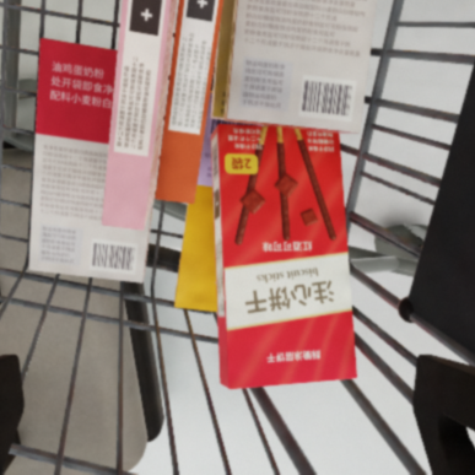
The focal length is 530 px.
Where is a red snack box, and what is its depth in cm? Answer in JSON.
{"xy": [271, 192], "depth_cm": 32.3}
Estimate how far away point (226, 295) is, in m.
0.307
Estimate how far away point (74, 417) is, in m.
0.717
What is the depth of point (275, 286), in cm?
31.5
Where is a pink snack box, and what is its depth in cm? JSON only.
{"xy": [151, 46], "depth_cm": 25.9}
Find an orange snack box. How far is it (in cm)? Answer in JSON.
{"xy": [187, 91], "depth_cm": 28.9}
